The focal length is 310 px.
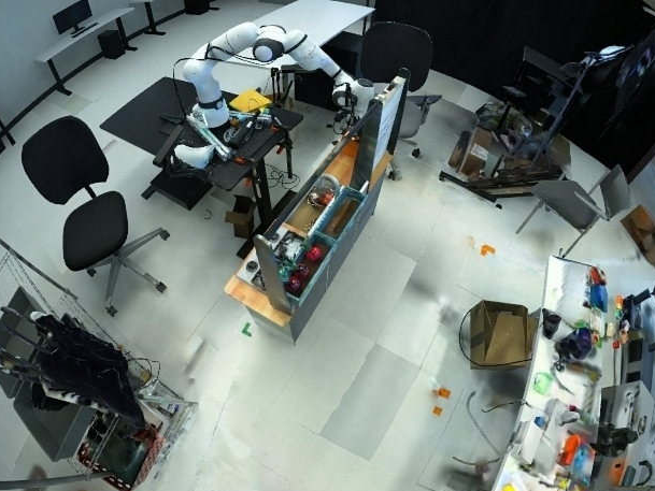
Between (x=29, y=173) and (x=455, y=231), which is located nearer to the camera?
(x=29, y=173)

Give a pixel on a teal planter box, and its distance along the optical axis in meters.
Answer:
[340, 221], 1.213 meters

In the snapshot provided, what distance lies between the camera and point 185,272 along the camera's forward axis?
182.8 centimetres

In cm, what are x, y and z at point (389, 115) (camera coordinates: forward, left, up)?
(128.3, -27.5, 57.9)

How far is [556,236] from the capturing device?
2129 millimetres

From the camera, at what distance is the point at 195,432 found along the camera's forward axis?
4.432 feet

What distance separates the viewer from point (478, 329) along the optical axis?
1.621m

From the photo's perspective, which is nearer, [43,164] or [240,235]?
[43,164]

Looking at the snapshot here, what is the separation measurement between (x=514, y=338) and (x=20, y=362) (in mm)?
2077

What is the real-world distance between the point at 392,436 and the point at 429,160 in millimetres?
2078

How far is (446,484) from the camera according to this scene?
124.9 centimetres

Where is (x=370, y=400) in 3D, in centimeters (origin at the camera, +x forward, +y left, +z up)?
(150.4, -22.6, -82.3)

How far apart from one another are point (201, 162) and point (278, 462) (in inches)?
59.01

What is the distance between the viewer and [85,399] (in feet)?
1.753

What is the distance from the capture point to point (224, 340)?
163.2 centimetres

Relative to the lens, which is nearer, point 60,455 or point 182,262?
point 60,455

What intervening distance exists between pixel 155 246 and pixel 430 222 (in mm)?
1923

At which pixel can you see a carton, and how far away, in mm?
[246, 203], 1907 mm

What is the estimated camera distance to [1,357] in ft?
1.121
